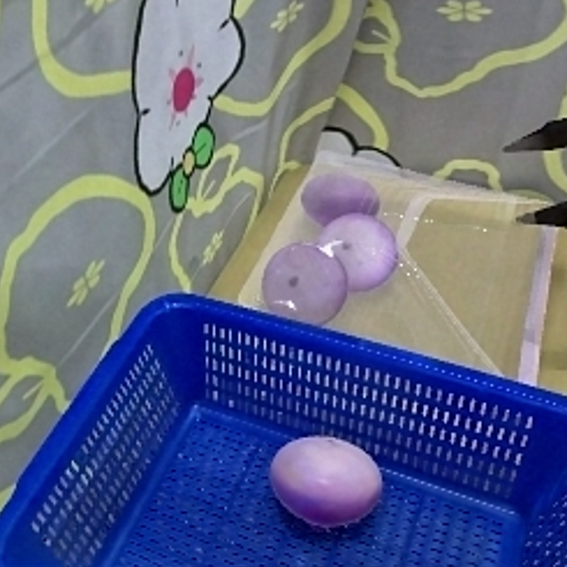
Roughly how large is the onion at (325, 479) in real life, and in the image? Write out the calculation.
Actual size: about 7.0 cm
Edge pixels: (289, 443), (363, 517)
Apparent size = sqrt((363 - 289)^2 + (517 - 443)^2) = 105 px
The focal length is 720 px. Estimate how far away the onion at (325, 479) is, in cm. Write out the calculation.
Depth = focal length * actual size / apparent size = 720 * 7.0 / 105 = 48.0 cm
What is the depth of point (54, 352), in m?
0.535
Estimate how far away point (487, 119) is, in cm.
76.1
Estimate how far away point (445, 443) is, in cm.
52.8
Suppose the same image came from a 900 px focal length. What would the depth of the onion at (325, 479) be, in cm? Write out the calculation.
Depth = focal length * actual size / apparent size = 900 * 7.0 / 105 = 60.0 cm
